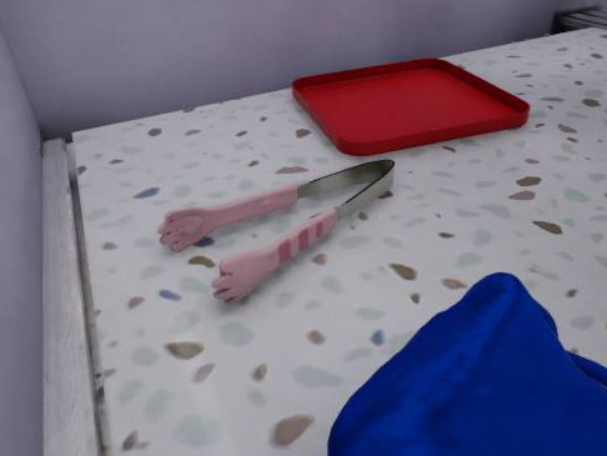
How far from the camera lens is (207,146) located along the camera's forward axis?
466 mm

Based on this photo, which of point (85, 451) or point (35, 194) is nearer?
point (85, 451)

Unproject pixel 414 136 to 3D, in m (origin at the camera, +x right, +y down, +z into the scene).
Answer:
(0.094, -0.077, 0.432)

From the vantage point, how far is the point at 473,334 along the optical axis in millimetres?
122

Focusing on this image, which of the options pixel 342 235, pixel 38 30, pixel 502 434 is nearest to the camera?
pixel 502 434

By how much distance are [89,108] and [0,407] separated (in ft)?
1.407

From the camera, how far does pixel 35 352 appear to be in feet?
0.904

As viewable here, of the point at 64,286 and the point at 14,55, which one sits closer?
the point at 64,286

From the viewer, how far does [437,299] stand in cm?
28.3

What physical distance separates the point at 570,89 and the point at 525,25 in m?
0.275

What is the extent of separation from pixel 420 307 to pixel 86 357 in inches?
7.42

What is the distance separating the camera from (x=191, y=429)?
0.223 m

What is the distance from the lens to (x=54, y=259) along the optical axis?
36.6 cm

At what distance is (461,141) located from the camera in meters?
0.444

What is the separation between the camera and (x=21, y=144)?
1.378 feet

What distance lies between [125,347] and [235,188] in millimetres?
169

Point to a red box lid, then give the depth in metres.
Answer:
[360,124], 0.485 metres

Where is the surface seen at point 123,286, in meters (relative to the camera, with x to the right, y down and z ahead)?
(-0.110, 0.036, 0.307)
